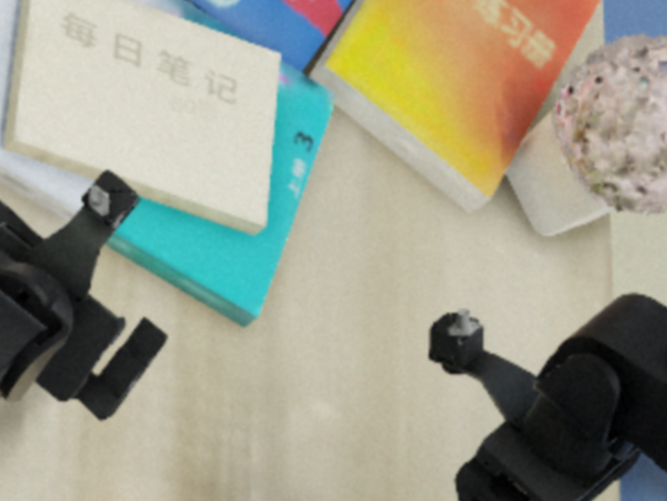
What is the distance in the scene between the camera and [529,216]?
276.1cm

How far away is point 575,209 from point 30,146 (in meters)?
0.424

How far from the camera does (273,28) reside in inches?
105.61

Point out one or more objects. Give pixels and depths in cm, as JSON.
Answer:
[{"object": "orange book", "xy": [500, 1], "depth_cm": 280.3}, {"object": "potted flower plant", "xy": [636, 107], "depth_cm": 265.1}]

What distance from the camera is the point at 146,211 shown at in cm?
256.8

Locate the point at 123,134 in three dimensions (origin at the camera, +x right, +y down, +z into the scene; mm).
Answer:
(-140, -77, 2562)

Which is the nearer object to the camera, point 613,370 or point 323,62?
point 613,370

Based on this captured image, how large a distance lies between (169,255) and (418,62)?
28.0 centimetres

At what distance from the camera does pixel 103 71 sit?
2575 mm

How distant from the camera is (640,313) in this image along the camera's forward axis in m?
2.244

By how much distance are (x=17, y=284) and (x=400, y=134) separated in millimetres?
487

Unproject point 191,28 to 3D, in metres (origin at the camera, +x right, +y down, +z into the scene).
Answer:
(-0.097, -0.153, 2.629)

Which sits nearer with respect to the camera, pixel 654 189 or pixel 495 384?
pixel 495 384

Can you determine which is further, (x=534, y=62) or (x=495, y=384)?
(x=534, y=62)

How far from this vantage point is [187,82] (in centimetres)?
260.8

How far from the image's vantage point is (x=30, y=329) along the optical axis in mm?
2255

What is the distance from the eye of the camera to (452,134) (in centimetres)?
272.5

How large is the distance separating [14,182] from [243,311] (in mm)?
179
